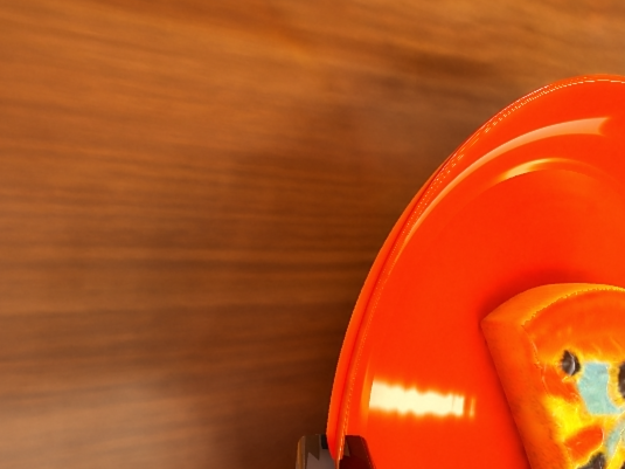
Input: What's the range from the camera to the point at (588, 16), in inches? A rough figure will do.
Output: 9 in.
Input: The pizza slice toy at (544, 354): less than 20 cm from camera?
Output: Yes.
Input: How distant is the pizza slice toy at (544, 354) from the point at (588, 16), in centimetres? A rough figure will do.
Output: 18 cm.
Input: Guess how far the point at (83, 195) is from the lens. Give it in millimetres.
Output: 133 mm.
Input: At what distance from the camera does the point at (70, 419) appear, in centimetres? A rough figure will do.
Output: 13 cm.
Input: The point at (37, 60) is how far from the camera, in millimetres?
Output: 128 mm.
